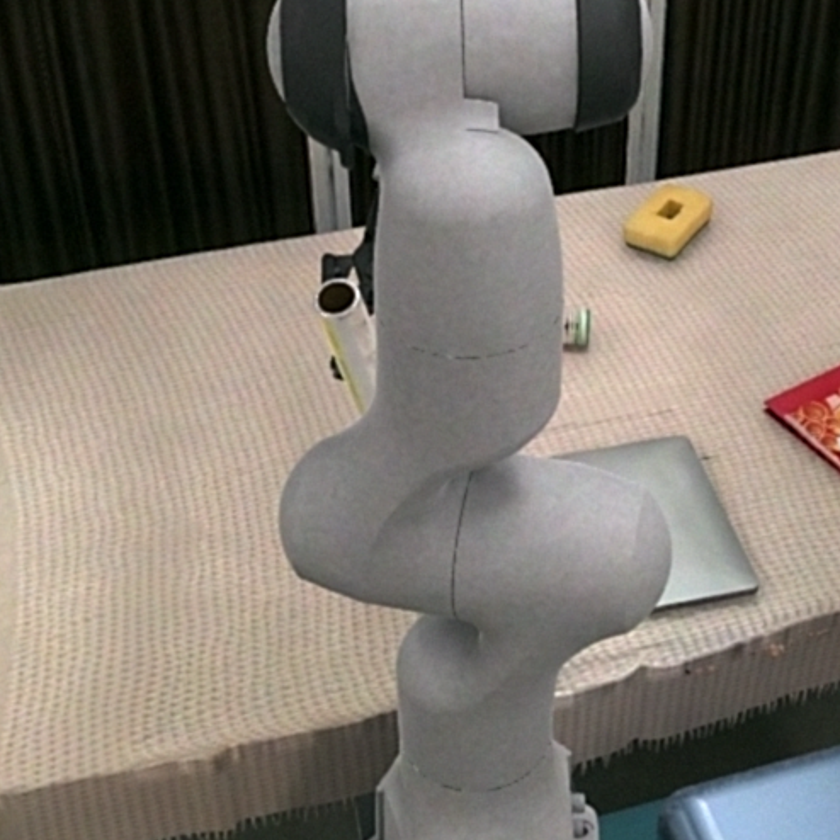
camera to the yellow sponge @ 653,230 distance pls
[m] Approx. 1.91 m
What's the minimum gripper opening that fits around the yellow sponge @ 653,230? [m] Approx. 0.07 m
